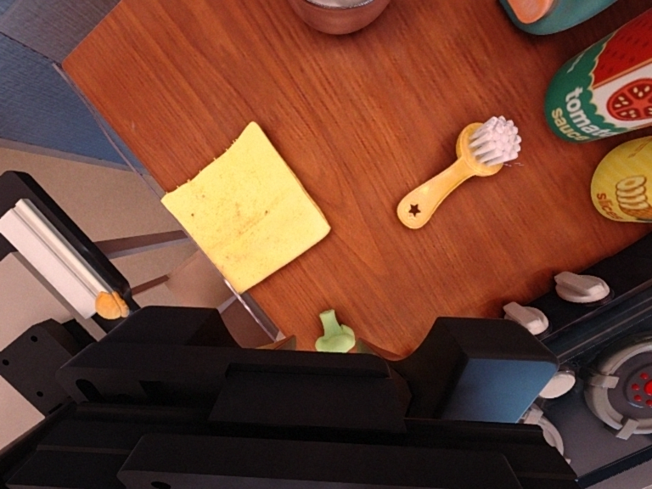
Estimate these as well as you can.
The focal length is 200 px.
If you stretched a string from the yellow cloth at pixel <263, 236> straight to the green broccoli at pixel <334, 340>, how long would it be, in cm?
10.5 centimetres.
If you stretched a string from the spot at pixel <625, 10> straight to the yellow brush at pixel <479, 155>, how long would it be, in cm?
14.7 centimetres.
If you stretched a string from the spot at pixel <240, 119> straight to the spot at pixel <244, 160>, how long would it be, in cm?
3.6 centimetres.
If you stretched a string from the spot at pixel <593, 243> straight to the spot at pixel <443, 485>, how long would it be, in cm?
26.8 centimetres.
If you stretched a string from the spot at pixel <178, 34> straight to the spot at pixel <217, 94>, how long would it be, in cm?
5.0 centimetres.
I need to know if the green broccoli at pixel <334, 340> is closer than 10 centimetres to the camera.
No.
